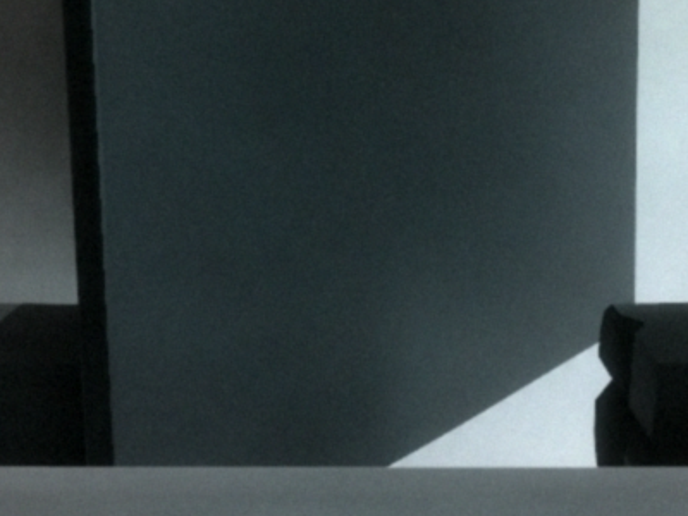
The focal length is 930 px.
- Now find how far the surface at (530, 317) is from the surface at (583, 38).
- 0.043m.
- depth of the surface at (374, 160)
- 0.094m.
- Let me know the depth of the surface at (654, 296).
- 0.228m.
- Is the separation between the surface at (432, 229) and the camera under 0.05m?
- No.
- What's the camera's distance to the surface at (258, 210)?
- 0.080m.
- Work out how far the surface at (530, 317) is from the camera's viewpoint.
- 0.127m.
